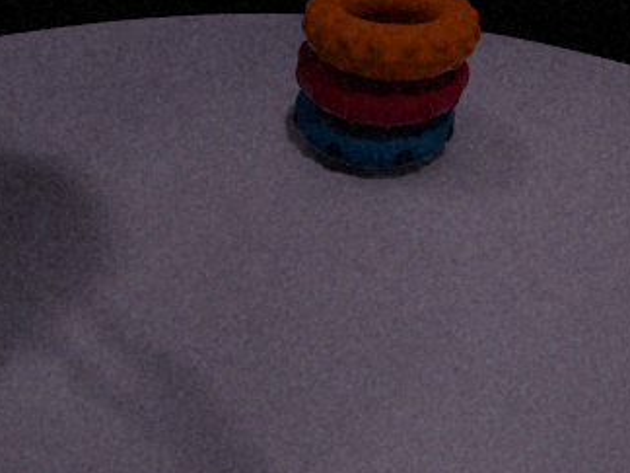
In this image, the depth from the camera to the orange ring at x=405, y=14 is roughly 21.4 cm.
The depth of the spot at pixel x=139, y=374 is 15.5 cm.
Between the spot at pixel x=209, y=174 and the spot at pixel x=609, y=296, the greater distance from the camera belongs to the spot at pixel x=209, y=174.
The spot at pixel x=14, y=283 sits 18.4 cm from the camera.
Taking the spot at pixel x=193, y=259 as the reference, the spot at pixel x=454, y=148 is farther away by 4.7 cm.
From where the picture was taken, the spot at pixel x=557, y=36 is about 106.2 cm away.
